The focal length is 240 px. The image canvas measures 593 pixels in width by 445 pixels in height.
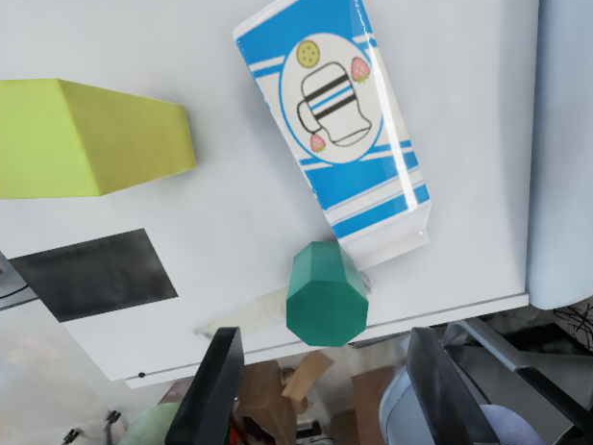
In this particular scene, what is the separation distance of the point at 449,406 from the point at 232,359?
0.067 metres

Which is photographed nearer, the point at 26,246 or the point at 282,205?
the point at 282,205

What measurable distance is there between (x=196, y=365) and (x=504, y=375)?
800 millimetres

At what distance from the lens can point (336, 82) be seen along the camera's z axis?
74mm

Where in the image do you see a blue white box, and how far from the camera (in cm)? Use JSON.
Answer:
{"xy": [344, 115], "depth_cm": 7.7}

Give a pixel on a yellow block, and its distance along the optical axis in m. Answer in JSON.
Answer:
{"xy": [66, 127], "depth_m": 0.066}

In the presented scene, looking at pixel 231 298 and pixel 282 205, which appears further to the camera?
pixel 231 298

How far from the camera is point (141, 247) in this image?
14.7 centimetres

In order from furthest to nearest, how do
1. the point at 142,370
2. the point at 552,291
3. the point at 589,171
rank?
1. the point at 142,370
2. the point at 552,291
3. the point at 589,171

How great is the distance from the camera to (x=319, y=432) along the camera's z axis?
1390mm

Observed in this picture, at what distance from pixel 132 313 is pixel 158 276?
0.123 ft

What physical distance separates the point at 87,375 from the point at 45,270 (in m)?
1.830

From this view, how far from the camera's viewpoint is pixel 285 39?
71mm

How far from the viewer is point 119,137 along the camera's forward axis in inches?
3.13

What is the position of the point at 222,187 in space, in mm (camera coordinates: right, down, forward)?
(-38, -18, 131)

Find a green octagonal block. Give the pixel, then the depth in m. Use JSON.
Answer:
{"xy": [330, 284], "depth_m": 0.100}

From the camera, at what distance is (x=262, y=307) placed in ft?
0.513

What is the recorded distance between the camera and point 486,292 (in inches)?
5.54

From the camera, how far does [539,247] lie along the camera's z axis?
4.81 inches

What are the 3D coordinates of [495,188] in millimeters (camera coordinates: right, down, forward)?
(107, -18, 118)
